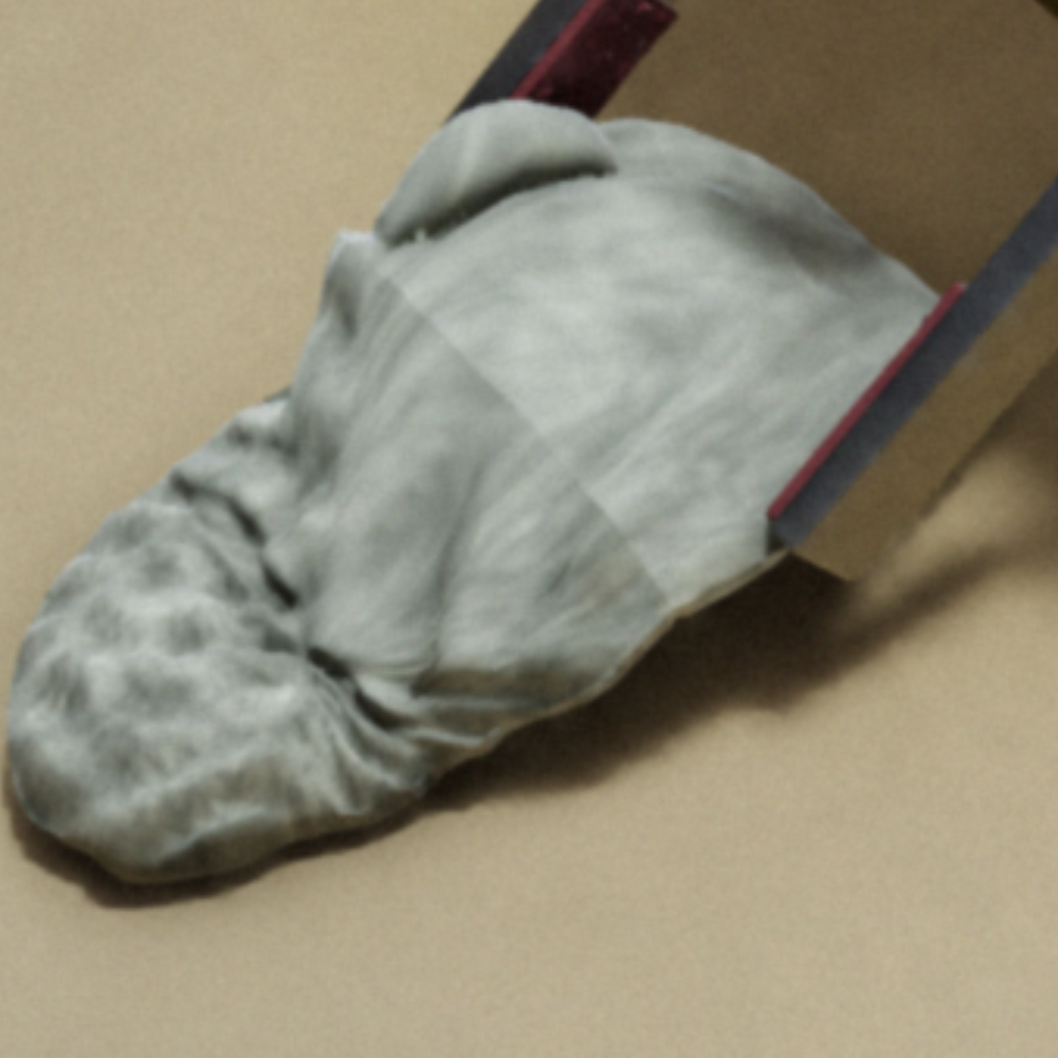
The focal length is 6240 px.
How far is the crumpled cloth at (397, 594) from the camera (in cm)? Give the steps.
Actual size: about 13.0 cm
Edge pixels: (163, 882), (755, 156)
Apparent size = sqrt((755 - 163)^2 + (882 - 156)^2) = 937 px
Distance from the camera = focal length * actual size / apparent size = 6240 * 13.0 / 937 = 86.6 cm
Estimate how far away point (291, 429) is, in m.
0.844
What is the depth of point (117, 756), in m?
0.818
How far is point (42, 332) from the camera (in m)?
0.900
